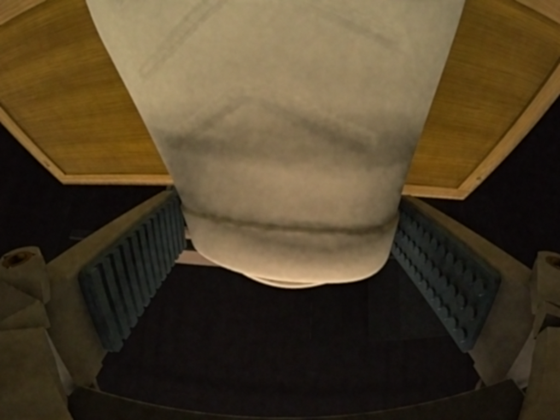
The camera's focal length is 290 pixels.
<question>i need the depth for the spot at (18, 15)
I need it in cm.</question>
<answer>I'd estimate 9.3 centimetres.</answer>
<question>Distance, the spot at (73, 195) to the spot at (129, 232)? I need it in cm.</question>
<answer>Close to 149.6 centimetres.</answer>
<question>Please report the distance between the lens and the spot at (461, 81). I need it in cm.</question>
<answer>Depth: 14.1 centimetres.</answer>
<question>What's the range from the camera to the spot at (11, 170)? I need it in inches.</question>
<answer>It's 41.1 inches away.</answer>
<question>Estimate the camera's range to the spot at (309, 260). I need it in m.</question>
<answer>0.066 metres or so.</answer>
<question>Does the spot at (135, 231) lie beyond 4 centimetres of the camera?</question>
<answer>Yes.</answer>
